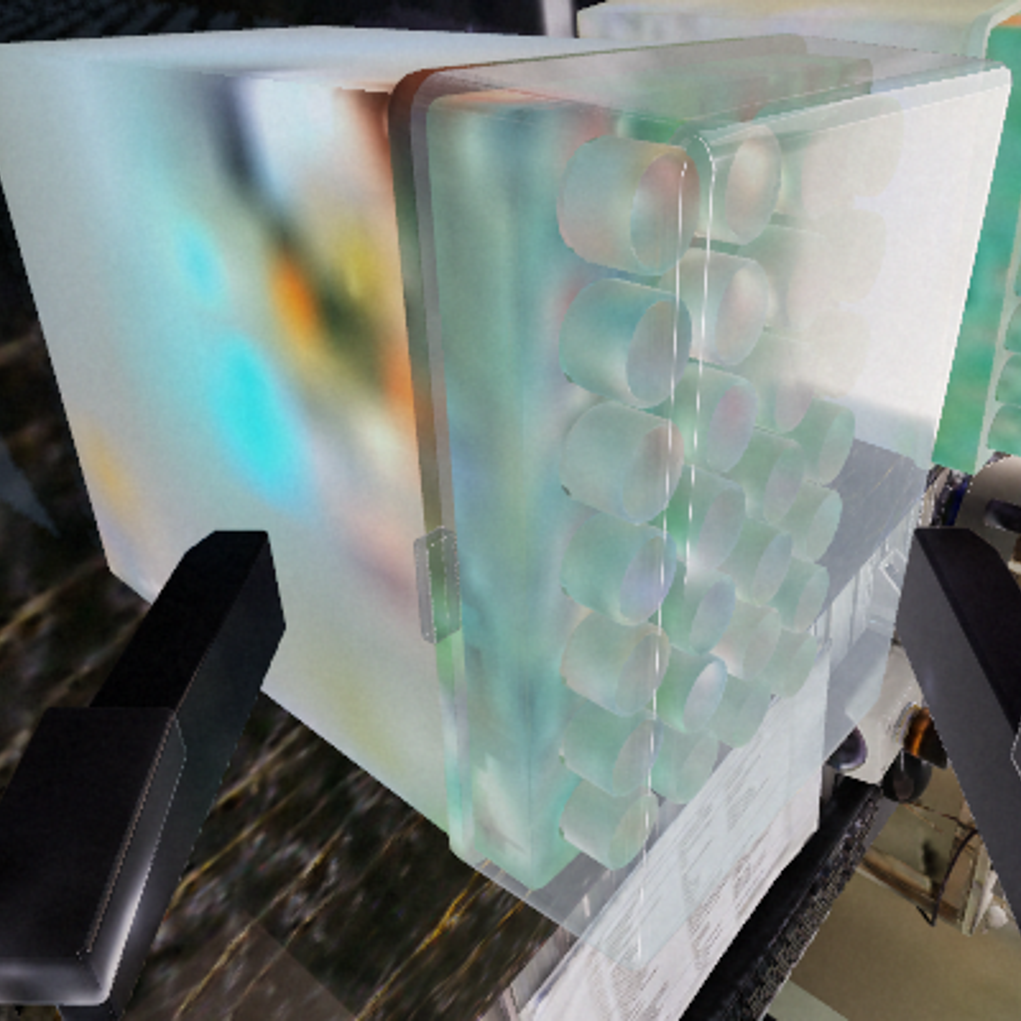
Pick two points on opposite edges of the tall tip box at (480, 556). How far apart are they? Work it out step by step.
Physical size: about 12.9 cm
Edges: (475, 869), (489, 33)
Apparent size = sqrt((489 - 475)^2 + (869 - 33)^2) = 836 px
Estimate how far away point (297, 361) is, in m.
0.142
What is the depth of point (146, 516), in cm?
20.4
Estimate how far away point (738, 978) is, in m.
0.709
